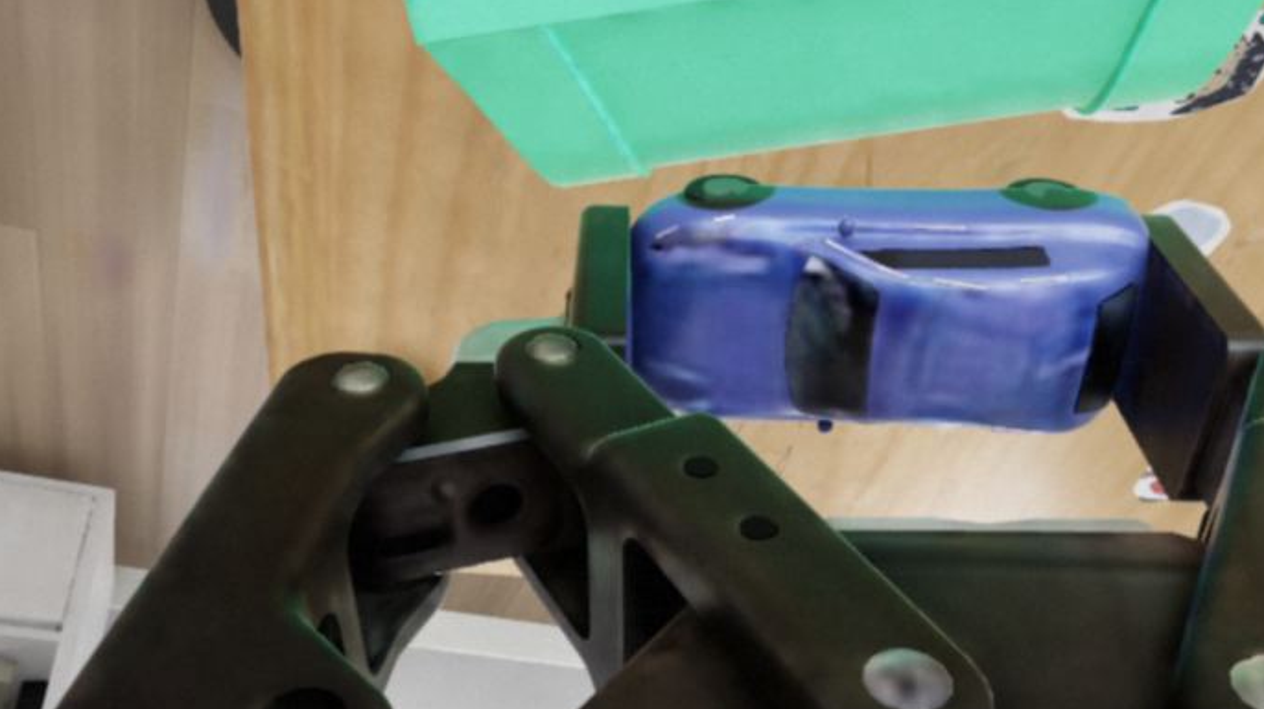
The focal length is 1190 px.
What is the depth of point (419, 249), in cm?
40.9
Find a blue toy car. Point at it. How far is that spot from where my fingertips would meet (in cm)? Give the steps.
Where the fingertips would meet: at (863, 255), depth ≈ 16.9 cm
Blue toy car: at (842, 323), depth ≈ 14.9 cm
Ahead = object depth − fingertip depth = 14.9 − 16.9 = -2.0 cm
Right of the fingertips ≈ -0.5 cm
Down from the fingertips ≈ 1.3 cm
Straight-line distance = √(ahead² + right² + down²) = √((-2.0)² + (-0.5)² + 1.3²) = 2.4 cm
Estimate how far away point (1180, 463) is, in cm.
14.0
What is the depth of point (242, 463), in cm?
10.2
